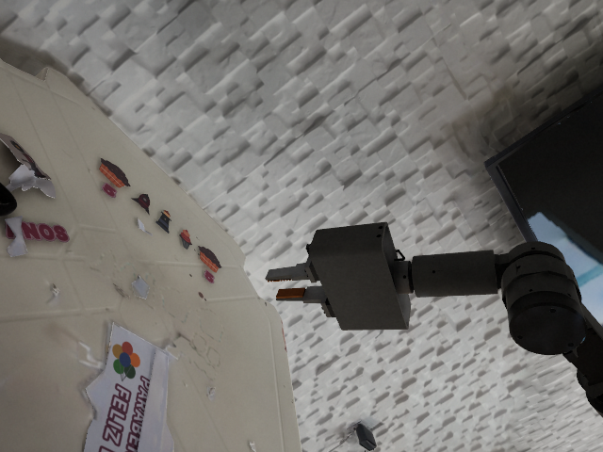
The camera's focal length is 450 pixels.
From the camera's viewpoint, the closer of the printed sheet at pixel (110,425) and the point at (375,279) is the printed sheet at pixel (110,425).
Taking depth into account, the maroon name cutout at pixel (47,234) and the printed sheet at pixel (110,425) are 0.19 meters apart.
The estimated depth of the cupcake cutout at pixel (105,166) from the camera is 0.59 meters.
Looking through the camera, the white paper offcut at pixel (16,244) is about 0.38 meters away.
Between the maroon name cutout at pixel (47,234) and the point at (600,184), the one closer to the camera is the maroon name cutout at pixel (47,234).
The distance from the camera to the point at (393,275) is 0.49 meters.
